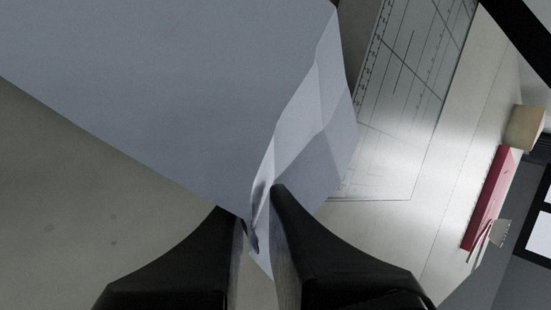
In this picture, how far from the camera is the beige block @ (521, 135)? about 93.2 centimeters
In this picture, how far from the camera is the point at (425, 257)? about 63.4 centimeters
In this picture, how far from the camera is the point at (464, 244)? about 95.6 centimeters
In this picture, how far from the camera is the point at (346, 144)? about 18.0 centimeters
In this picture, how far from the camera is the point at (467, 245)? about 95.2 centimeters
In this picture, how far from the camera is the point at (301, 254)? about 6.7 centimeters
